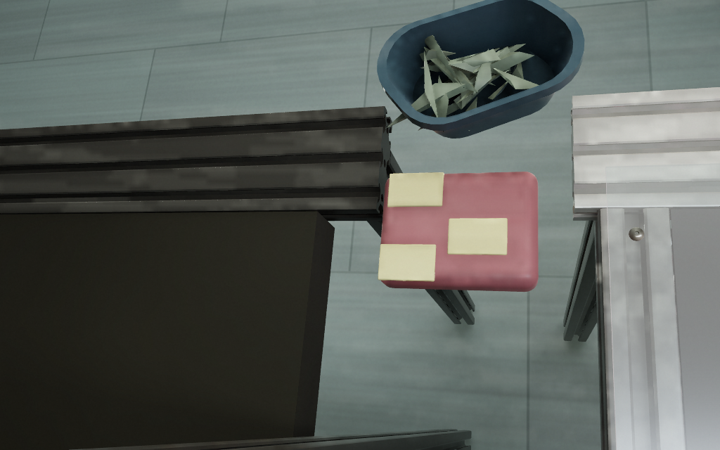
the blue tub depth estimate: 449 mm.
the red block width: 107 mm.
